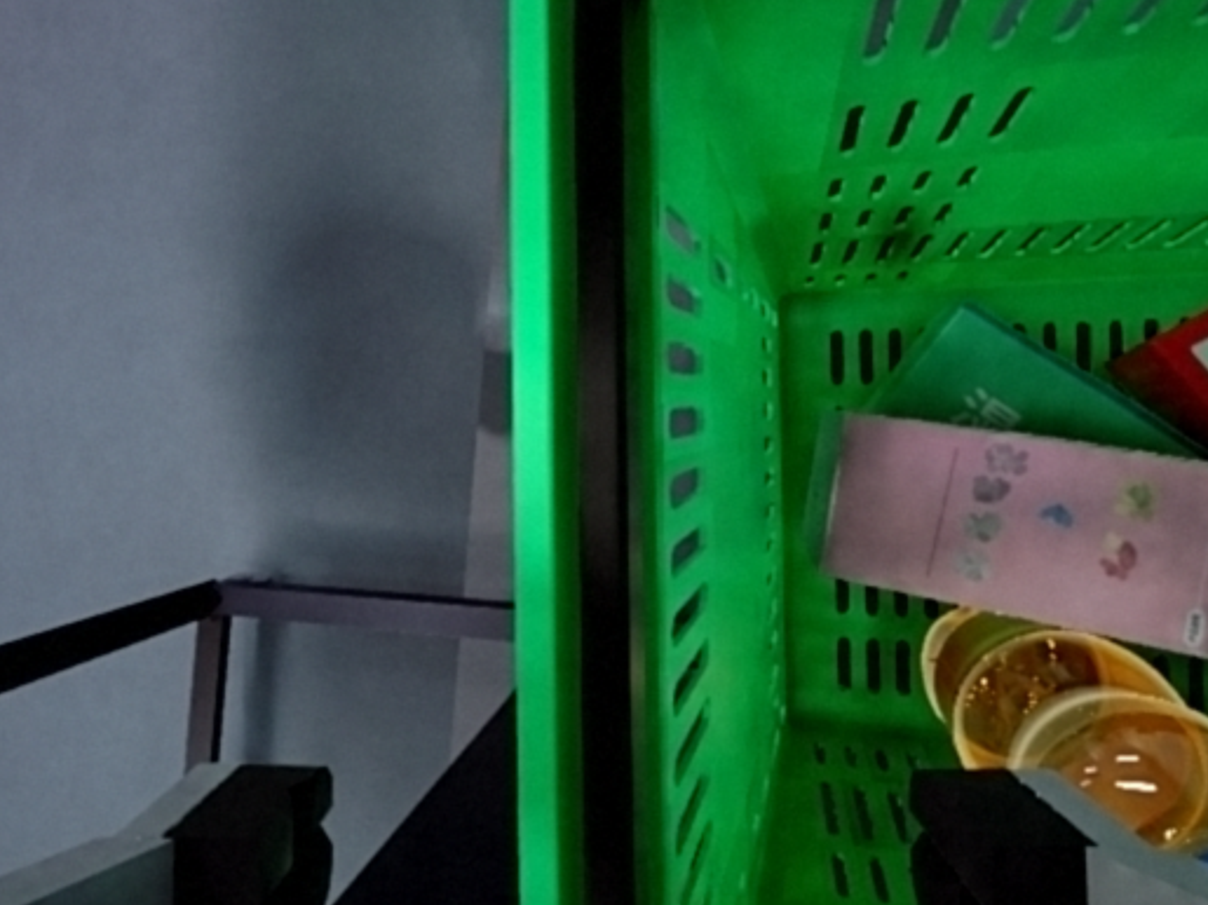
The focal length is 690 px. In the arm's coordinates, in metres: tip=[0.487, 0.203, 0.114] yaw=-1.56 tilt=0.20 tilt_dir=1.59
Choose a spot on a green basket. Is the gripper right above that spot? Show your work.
Green basket: at (660, 1)
Where the gripper would land: (656, 700)
Error right in the picture ≈ 0.001 m
Error up in the picture ≈ 0.123 m
Picture right, in the arm's axes = (cos(yaw), sin(yaw)) = (cos(-1.56), sin(-1.56)) = (0.011, -1.000)
Picture up, in the arm's axes = (-sin(yaw), cos(yaw)) = (1.000, 0.011)
Move = error right * picture right + error up * picture up = 0.001 * (0.011, -1.000) + 0.123 * (1.000, 0.011) = (0.123, 0.000) m
Goal = tip + move = (0.487, 0.203) + (0.123, 0.000) = (0.610, 0.203) m
Length of the move = sqrt(0.123^2 + 0.000^2) = 0.123 m
Lined up (within 0.02 m)? 0.123 >= 0.02, so no
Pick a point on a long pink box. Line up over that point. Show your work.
Long pink box: at (1171, 545)
Where the gripper would land: (656, 700)
Error right in the picture ≈ 0.124 m
Error up in the picture ≈ 0.014 m
Picture right, in the arm's axes = (cos(yaw), sin(yaw)) = (cos(-1.56), sin(-1.56)) = (0.011, -1.000)
Picture up, in the arm's axes = (-sin(yaw), cos(yaw)) = (1.000, 0.011)
Move = error right * picture right + error up * picture up = 0.124 * (0.011, -1.000) + 0.014 * (1.000, 0.011) = (0.015, -0.124) m
Goal = tip + move = (0.487, 0.203) + (0.015, -0.124) = (0.502, 0.079) m
Length of the move = sqrt(0.015^2 + (-0.124)^2) = 0.125 m
Lined up to begin with (within 0.02 m)? 0.125 >= 0.02, so no
